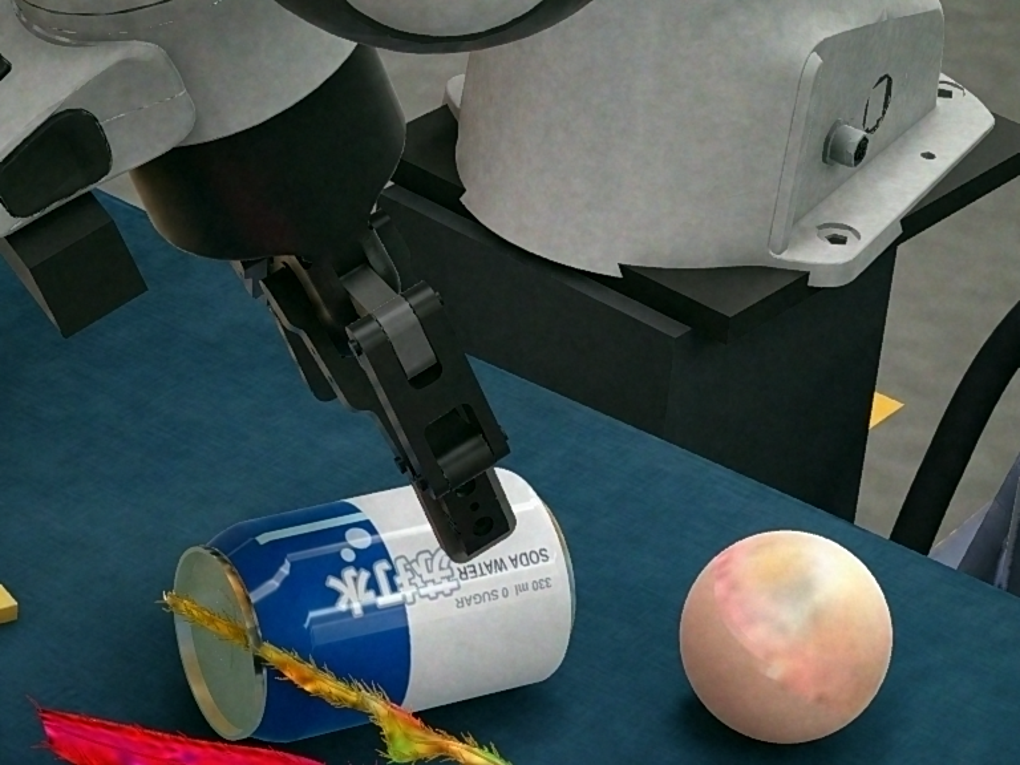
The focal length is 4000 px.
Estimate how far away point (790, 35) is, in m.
1.398
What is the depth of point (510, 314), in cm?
145.2
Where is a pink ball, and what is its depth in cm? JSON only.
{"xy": [763, 655], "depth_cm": 116.5}
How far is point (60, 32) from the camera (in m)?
1.013
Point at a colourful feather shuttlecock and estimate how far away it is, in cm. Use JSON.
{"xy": [397, 736], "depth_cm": 111.1}
